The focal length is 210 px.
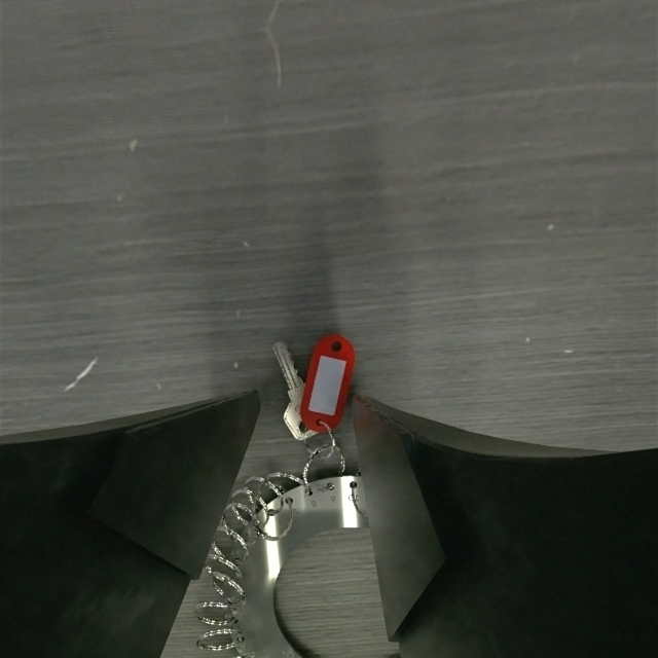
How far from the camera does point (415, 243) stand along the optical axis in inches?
4.15

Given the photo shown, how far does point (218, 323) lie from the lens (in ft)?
0.36

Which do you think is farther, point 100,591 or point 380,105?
point 380,105

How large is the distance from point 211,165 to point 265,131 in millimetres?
32

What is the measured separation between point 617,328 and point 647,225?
5.3 centimetres

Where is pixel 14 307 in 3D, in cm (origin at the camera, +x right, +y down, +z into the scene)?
(-16.7, -1.1, 11.0)

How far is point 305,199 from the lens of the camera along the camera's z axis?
0.10 m

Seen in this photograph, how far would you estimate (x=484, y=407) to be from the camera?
10.8cm

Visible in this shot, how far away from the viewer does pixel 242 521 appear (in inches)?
4.30

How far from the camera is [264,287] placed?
107 millimetres

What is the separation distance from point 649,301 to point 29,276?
32.1 centimetres

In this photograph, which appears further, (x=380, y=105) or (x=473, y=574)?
(x=380, y=105)

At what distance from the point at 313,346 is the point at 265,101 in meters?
0.13

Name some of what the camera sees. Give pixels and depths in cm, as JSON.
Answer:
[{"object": "silver keyring", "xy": [258, 587], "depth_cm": 10.9}]

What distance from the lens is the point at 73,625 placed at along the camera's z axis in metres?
0.03

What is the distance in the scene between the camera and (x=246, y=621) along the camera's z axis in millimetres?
111

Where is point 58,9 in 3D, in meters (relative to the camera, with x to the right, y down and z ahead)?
(-0.135, -0.159, 0.103)
